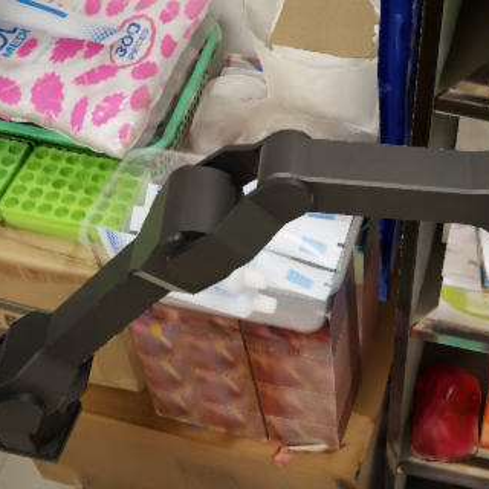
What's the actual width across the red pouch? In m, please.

Looks like 0.09 m.

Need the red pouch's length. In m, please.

Probably 0.13 m.

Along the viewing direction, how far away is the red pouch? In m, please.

About 1.31 m from the camera.

